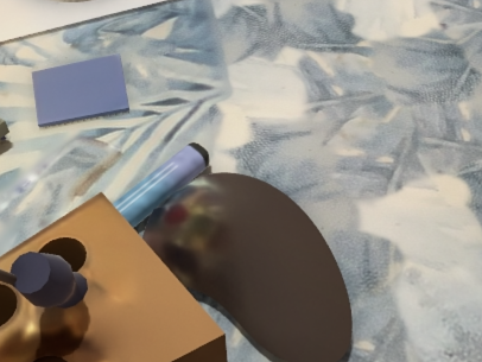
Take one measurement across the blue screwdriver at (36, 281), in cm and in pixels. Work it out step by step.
Physical span: about 1.9 cm
Edge pixels: (26, 298), (53, 254)
Apparent span = sqrt((53 - 26)^2 + (298 - 254)^2) = 52 px
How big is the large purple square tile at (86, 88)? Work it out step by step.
Physical span: about 6.2 cm
Edge pixels: (34, 98), (124, 82)
Apparent span = sqrt((124 - 34)^2 + (98 - 82)^2) = 91 px
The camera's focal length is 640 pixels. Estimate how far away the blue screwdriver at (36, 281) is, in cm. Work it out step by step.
Depth = focal length * physical span / apparent span = 640 * 1.9 / 52 = 23.4 cm
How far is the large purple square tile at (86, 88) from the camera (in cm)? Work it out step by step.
Depth = focal length * physical span / apparent span = 640 * 6.2 / 91 = 43.6 cm
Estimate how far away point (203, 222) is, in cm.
37.0
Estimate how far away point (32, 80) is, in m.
0.45
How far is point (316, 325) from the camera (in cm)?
33.6
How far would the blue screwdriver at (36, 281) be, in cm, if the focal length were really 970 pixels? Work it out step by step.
Depth = focal length * physical span / apparent span = 970 * 1.9 / 52 = 35.4 cm
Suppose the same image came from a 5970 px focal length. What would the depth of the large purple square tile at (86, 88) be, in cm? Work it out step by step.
Depth = focal length * physical span / apparent span = 5970 * 6.2 / 91 = 406.7 cm
